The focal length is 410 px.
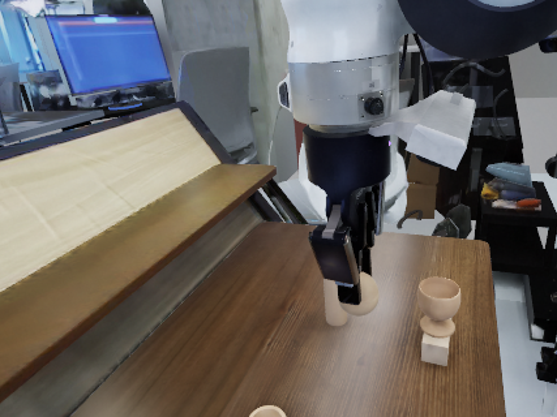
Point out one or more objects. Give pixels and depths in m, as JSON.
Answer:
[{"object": "wooden egg cup", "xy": [442, 293], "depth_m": 0.487}, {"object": "wooden arch block", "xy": [437, 356], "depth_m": 0.470}]

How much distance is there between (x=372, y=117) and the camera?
1.001ft

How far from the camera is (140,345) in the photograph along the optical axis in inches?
22.31

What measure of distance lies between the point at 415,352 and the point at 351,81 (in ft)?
1.17

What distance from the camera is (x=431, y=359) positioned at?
47.5cm

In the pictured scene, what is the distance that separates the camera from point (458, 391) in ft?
1.44

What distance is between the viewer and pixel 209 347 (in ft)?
1.80

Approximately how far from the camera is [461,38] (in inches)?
8.10

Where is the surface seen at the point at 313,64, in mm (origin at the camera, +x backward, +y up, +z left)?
(-296, 105, -26)

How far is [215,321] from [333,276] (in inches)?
11.63

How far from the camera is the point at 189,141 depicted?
873mm

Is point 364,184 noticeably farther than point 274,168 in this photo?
No

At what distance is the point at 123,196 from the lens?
0.68 m

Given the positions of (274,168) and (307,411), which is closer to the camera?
(307,411)

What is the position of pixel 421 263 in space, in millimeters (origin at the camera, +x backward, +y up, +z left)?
(-674, -93, -241)

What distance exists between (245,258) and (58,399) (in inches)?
14.11

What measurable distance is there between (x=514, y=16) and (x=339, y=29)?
0.12m

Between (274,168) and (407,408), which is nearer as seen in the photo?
(407,408)
